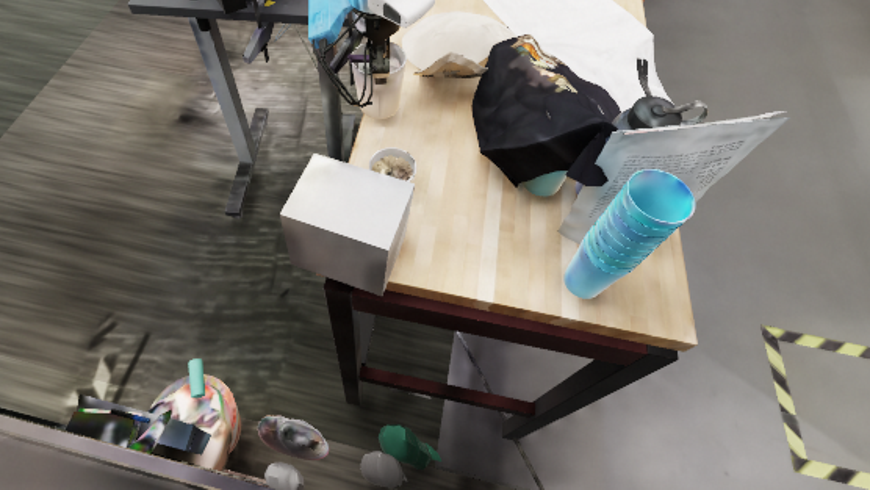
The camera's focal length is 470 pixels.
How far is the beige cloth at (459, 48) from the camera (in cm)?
103.0
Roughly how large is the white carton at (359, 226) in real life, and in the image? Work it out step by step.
Actual span ≈ 18.9 cm
Opposite edges: (288, 201), (403, 242)
Span in the image = √((403 - 288)² + (242 - 201)²) = 122 px
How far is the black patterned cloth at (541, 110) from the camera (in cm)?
84.7
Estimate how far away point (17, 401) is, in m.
1.600
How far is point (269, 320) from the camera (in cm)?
176.6
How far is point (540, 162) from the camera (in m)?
0.765
